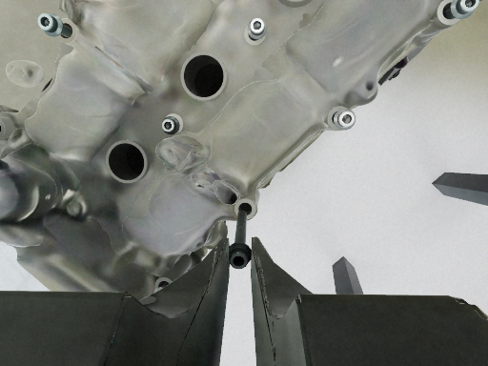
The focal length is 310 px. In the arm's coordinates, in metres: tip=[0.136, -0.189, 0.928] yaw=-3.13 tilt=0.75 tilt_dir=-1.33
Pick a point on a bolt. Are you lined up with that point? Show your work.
Bolt: at (346, 122)
Going straight down, the gripper lands at: (306, 173)
Error right in the picture ≈ 0.051 m
Error up in the picture ≈ 0.055 m
Picture right, in the arm's axes = (cos(yaw), sin(yaw)) = (cos(-3.13), sin(-3.13)) = (-1.000, -0.012)
Picture up, in the arm's axes = (-sin(yaw), cos(yaw)) = (0.012, -1.000)
Move = error right · picture right + error up · picture up = 0.051 · (-1.000, -0.012) + 0.055 · (0.012, -1.000) = (-0.050, -0.056) m
Target = tip + move = (0.136, -0.189) + (-0.050, -0.056) = (0.086, -0.245) m
Distance to move = √((-0.050)² + (-0.056)²) = 0.075 m
Lined up (within 0.02 m)? 0.075 ≥ 0.02, so no
